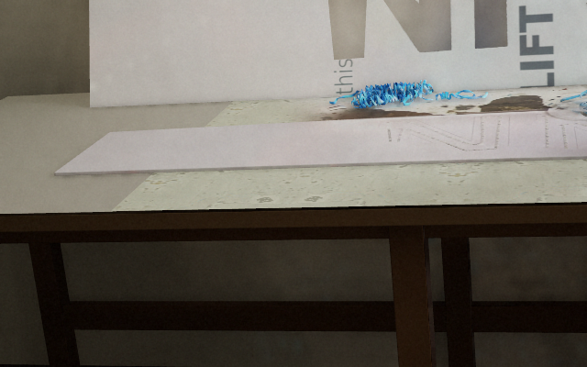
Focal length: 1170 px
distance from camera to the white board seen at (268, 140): 2.29 m.
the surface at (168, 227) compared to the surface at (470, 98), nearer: The surface at (168, 227).
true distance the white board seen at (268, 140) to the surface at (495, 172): 0.51 m.
